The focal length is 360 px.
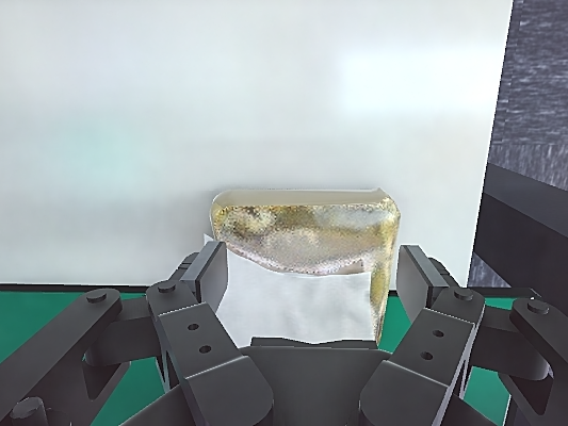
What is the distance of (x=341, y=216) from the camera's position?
232 mm

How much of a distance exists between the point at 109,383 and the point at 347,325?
0.570ft

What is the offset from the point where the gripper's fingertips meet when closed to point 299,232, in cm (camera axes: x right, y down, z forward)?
(-0.1, -0.8, 8.0)

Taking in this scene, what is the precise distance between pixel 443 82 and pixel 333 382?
225 mm

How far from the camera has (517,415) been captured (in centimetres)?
78.0

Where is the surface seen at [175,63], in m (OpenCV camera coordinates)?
(-0.072, -0.100, 0.245)

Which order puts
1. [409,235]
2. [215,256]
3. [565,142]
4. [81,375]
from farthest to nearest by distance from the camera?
[565,142], [409,235], [215,256], [81,375]

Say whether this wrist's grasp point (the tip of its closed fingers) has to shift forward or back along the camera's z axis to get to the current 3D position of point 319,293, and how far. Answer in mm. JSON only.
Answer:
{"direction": "forward", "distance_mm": 85}

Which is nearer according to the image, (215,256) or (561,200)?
(215,256)

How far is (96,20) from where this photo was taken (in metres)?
0.24

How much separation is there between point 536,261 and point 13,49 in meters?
0.67

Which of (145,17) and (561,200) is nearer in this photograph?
(145,17)

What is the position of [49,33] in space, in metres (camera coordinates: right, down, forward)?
(-0.154, -0.118, 0.245)

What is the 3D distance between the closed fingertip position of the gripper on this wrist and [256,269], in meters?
0.09

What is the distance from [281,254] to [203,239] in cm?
7.5

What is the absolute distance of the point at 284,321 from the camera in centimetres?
25.0

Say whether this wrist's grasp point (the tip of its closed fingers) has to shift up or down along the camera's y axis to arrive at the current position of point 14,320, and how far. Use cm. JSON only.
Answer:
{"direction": "down", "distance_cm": 6.9}

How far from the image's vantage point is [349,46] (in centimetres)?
23.5

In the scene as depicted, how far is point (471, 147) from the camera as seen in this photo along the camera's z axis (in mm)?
248

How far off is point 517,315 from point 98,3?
0.927 ft

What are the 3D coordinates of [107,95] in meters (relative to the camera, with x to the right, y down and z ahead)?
(-0.122, -0.081, 0.255)

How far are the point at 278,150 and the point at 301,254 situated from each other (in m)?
0.08

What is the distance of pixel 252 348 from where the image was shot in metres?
0.09

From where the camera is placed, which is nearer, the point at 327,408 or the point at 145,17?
the point at 327,408

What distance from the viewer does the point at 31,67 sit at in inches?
9.96

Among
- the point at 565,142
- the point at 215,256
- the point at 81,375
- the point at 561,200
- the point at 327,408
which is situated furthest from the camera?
the point at 565,142

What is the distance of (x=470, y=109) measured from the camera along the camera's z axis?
0.24m
